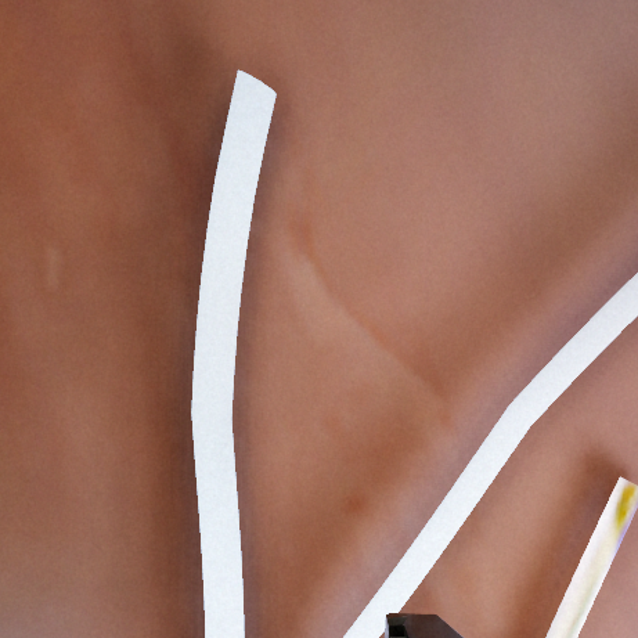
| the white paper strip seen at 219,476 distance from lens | 10.9 centimeters |
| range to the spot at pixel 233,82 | 11.6 centimeters |
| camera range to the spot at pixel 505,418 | 11.2 centimeters |
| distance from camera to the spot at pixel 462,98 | 11.8 centimeters |
